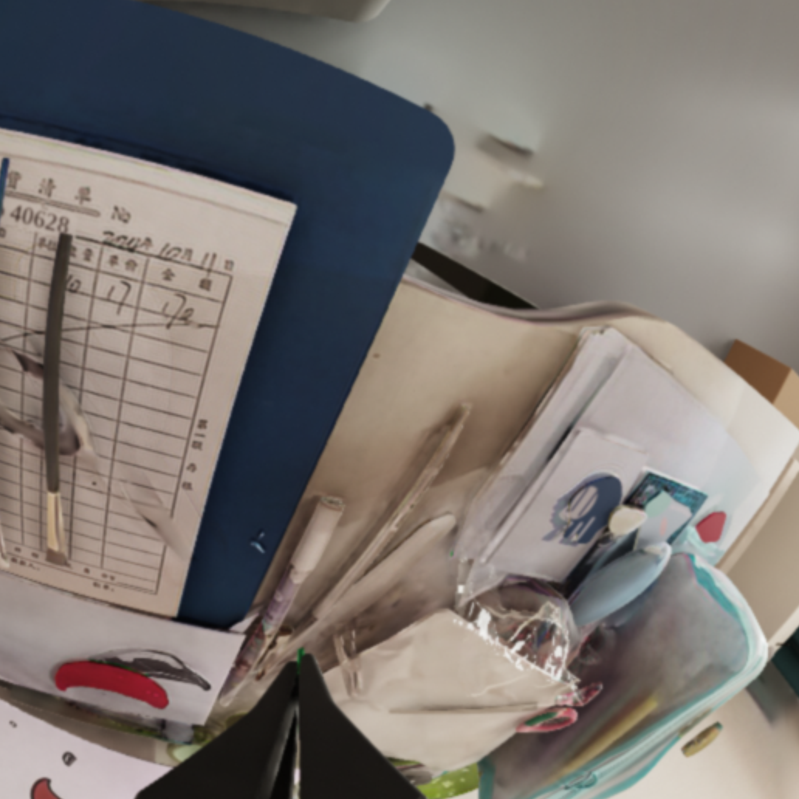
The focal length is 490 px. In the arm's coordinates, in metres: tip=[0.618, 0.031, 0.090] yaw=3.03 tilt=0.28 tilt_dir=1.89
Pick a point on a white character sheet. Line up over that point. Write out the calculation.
White character sheet: pixel (68, 790)
Where the gripper would land: (287, 524)
Gap right in the picture: about -0.119 m
Gap up in the picture: about -0.116 m
Picture right, in the arm's axes = (cos(yaw), sin(yaw)) = (cos(3.03), sin(3.03)) = (-0.994, 0.111)
Picture up, in the arm's axes = (-sin(yaw), cos(yaw)) = (-0.111, -0.994)
Move = gap right * picture right + gap up * picture up = -0.119 * (-0.994, 0.111) + (-0.116) * (-0.111, -0.994) = (0.131, 0.102) m
Goal = tip + move = (0.618, 0.031) + (0.131, 0.102) = (0.749, 0.133) m
Distance to move = sqrt(0.131^2 + 0.102^2) = 0.166 m
Already lined up (within 0.02 m)? 0.166 >= 0.02, so no
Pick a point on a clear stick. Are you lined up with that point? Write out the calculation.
Clear stick: pixel (397, 522)
Where the gripper would land: (287, 524)
Gap right in the picture: about 0.043 m
Gap up in the picture: about 0.002 m
Picture right, in the arm's axes = (cos(yaw), sin(yaw)) = (cos(3.03), sin(3.03)) = (-0.994, 0.111)
Picture up, in the arm's axes = (-sin(yaw), cos(yaw)) = (-0.111, -0.994)
Move = gap right * picture right + gap up * picture up = 0.043 * (-0.994, 0.111) + 0.002 * (-0.111, -0.994) = (-0.043, 0.003) m
Goal = tip + move = (0.618, 0.031) + (-0.043, 0.003) = (0.575, 0.034) m
Distance to move = sqrt((-0.043)^2 + 0.003^2) = 0.043 m
Lined up (within 0.02 m)? 0.043 >= 0.02, so no
